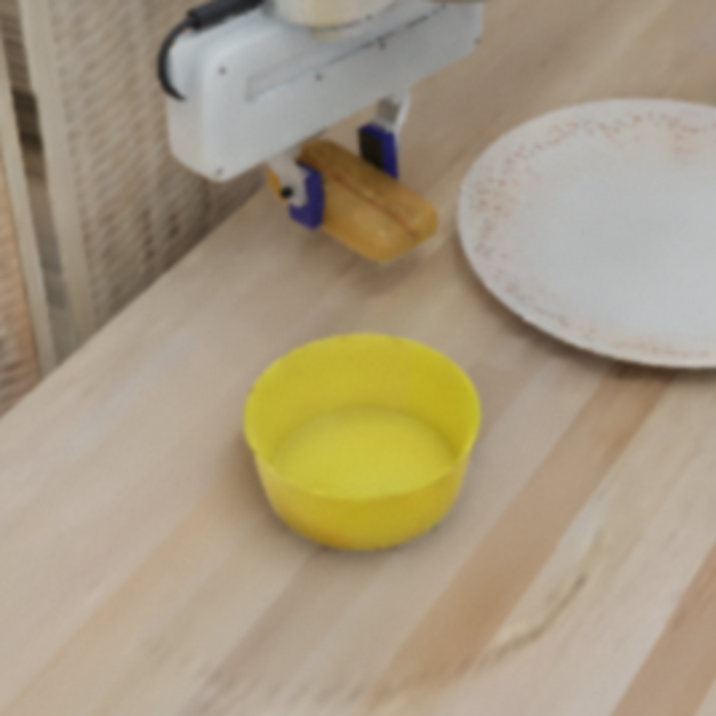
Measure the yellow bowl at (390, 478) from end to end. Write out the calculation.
Actual size ≈ 11.4 cm
Endpoints: (246, 441), (474, 441)
Size in the image = 474 - 246 = 228 px
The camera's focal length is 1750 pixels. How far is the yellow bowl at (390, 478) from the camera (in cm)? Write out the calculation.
Distance from the camera = focal length · actual size / size in the image = 1750 · 11.4 / 228 = 87.5 cm
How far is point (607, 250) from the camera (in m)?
1.052
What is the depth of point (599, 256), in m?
1.048
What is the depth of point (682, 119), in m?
1.139
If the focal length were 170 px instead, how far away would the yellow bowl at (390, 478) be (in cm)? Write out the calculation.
Distance from the camera = focal length · actual size / size in the image = 170 · 11.4 / 228 = 8.5 cm
